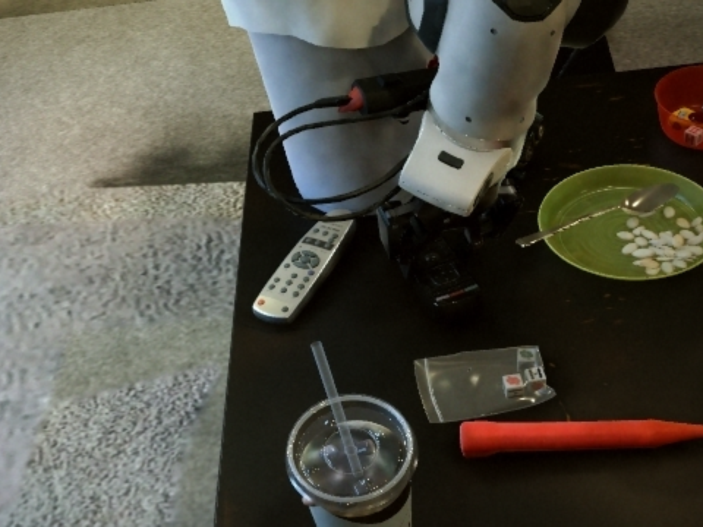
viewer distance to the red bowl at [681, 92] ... 117 cm
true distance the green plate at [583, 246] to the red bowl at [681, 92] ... 29 cm
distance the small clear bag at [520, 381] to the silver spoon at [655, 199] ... 30 cm
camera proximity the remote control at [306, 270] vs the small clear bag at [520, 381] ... the small clear bag
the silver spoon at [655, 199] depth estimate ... 105 cm
